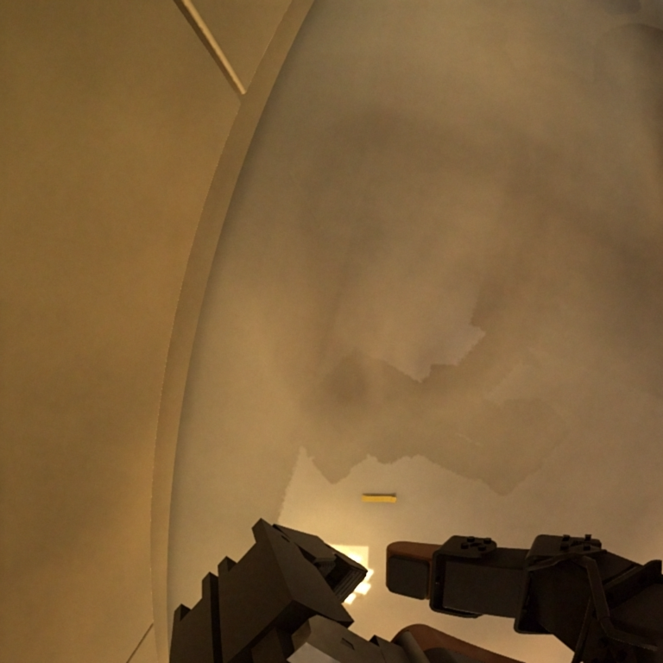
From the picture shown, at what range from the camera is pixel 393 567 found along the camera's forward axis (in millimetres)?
135

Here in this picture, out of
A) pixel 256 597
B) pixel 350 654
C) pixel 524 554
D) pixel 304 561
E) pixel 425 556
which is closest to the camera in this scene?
pixel 350 654

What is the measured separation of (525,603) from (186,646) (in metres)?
0.135

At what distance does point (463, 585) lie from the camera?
0.114 meters

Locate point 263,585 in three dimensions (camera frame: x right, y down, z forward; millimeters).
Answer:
(-16, 61, 66)

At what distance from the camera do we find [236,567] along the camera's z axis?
0.085 m

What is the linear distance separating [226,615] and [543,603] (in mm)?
123

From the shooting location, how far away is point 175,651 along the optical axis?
64 millimetres

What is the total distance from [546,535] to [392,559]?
0.072m

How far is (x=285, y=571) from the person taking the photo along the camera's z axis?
0.069 metres

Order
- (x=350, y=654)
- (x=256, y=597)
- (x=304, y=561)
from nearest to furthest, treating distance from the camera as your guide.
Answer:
(x=350, y=654), (x=256, y=597), (x=304, y=561)

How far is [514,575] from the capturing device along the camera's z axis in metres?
0.101

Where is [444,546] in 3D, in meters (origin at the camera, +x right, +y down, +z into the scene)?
(0.051, 0.097, 0.129)

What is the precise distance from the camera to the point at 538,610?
0.300 feet

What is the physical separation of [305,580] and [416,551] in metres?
0.092

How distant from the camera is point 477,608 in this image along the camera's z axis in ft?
0.348

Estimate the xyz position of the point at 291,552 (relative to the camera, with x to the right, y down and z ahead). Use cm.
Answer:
(-1.2, 6.7, 8.9)

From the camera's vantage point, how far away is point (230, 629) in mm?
57

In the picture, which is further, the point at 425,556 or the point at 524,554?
the point at 425,556

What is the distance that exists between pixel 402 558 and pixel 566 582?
7.6 cm

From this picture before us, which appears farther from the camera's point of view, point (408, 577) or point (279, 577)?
point (408, 577)

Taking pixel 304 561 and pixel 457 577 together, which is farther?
pixel 457 577
